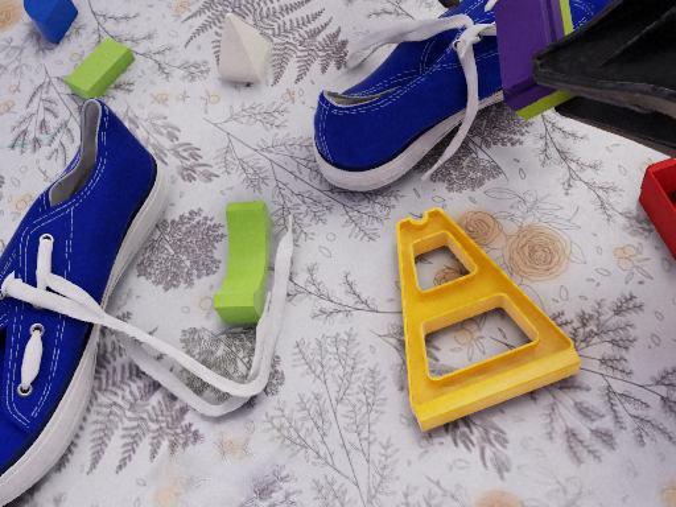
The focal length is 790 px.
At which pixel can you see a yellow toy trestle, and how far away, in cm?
(431, 310), 46.6 cm

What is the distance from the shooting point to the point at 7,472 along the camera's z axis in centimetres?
43.6

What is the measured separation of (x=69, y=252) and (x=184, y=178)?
113mm

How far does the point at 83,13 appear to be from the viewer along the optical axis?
0.66 m

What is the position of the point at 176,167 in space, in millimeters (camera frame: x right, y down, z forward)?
(-116, -62, 563)

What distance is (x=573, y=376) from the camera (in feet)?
1.45

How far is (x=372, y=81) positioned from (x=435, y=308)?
0.16 metres

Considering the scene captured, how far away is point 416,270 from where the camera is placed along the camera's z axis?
19.37 inches

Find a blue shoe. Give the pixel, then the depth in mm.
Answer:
[446,58], 496 mm

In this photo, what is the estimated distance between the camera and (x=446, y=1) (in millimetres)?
454

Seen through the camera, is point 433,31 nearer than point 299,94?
Yes

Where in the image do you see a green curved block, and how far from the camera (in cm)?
[243, 226], 50.7 cm

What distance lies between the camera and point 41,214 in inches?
18.76

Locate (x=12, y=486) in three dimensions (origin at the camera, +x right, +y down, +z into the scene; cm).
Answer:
(-18.3, 13.1, 44.2)

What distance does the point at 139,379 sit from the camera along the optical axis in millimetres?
485

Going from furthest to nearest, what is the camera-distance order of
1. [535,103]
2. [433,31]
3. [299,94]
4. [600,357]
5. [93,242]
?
[299,94] → [433,31] → [93,242] → [600,357] → [535,103]

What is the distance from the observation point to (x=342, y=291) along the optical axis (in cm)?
49.3

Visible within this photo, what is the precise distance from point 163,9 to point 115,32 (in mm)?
43

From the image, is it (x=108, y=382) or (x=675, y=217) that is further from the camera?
(x=108, y=382)

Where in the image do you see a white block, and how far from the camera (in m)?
(250,66), 0.578 m

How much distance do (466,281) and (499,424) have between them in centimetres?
8.6
